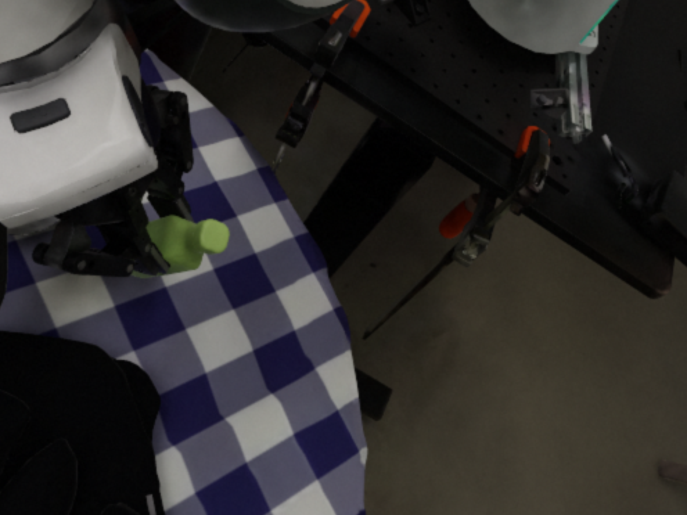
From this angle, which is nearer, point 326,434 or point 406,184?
point 326,434

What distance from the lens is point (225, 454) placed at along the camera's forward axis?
1.732 feet

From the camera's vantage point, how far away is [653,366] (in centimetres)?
173.3

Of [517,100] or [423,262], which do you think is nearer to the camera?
[517,100]

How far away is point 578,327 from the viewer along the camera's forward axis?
5.543 ft

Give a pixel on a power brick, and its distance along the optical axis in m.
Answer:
(671, 206), 0.585 m

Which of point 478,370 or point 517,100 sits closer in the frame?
point 517,100

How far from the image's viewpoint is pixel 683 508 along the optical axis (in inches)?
62.05

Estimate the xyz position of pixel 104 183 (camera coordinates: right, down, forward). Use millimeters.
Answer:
(-95, -30, 264)

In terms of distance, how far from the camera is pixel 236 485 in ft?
1.71

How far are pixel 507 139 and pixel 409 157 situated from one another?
136 millimetres

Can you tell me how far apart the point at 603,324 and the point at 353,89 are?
4.682 ft

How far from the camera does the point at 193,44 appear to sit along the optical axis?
1.22 meters

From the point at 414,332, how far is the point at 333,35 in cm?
107.6

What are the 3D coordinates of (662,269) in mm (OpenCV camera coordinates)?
(315, 12, 591)

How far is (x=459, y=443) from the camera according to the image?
56.22 inches

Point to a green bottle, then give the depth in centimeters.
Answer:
(182, 242), 44.4 centimeters

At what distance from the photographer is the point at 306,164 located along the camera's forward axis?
1580 millimetres

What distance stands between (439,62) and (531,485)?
117.0cm
